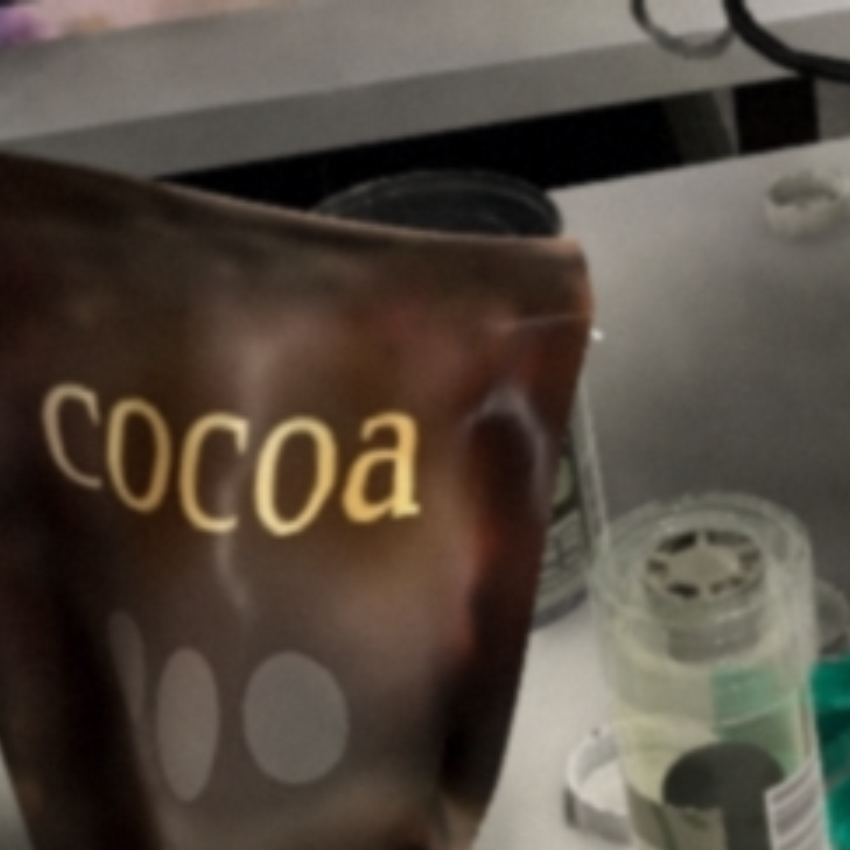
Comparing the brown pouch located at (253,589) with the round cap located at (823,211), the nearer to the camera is the brown pouch.
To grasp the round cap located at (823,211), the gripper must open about 2.7 cm.
